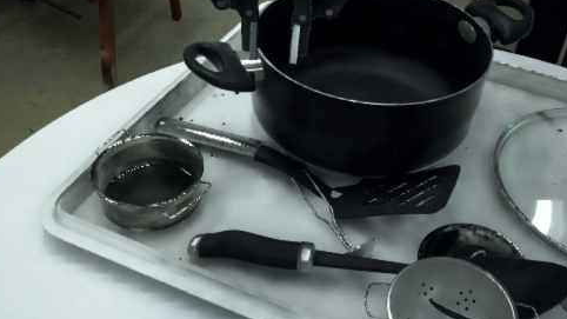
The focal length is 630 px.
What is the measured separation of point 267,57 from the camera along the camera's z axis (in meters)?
0.710

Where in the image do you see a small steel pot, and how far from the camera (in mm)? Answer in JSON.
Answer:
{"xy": [125, 179], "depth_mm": 614}

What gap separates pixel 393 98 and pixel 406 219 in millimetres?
193

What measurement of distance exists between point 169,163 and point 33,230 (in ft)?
0.440

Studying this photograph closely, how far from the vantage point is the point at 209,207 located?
588 mm

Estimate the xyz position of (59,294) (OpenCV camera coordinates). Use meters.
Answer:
(-0.177, 0.108, 0.521)

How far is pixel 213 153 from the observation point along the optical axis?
0.645 m

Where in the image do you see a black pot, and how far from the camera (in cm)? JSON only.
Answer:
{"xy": [402, 55], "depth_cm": 76.0}

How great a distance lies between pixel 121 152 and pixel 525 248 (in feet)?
1.264

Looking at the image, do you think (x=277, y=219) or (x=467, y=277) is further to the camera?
(x=277, y=219)

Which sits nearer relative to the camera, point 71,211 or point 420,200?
point 420,200

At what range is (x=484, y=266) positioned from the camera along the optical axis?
0.522m

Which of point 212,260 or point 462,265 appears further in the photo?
point 212,260

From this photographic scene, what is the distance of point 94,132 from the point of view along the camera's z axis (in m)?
0.673

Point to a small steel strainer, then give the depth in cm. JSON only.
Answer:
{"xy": [448, 274], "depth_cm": 49.8}

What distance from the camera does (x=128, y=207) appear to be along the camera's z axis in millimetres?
544

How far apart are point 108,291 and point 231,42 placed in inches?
13.77

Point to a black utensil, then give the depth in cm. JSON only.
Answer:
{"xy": [304, 259], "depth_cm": 51.1}

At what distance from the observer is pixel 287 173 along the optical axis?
0.604m

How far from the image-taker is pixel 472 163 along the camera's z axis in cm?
64.2

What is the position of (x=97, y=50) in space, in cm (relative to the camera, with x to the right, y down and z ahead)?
(-59.6, -35.2, 207.2)
